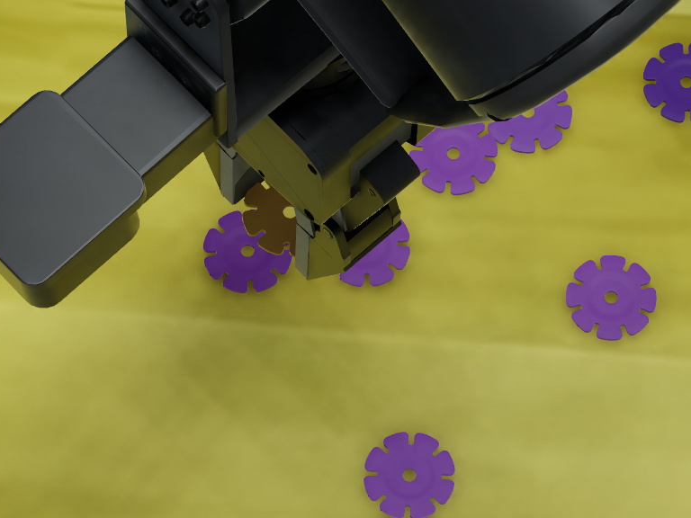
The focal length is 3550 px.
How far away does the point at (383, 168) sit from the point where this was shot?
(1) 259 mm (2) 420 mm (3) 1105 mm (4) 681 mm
3
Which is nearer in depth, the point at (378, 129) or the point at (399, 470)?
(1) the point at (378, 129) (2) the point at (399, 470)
1
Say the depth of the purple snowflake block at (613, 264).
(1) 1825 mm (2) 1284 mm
2
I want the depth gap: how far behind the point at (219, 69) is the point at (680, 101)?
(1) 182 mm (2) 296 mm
2
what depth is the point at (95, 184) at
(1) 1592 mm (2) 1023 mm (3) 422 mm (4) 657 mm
2
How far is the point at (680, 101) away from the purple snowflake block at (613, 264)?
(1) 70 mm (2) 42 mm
1
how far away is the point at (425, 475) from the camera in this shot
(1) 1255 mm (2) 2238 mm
1
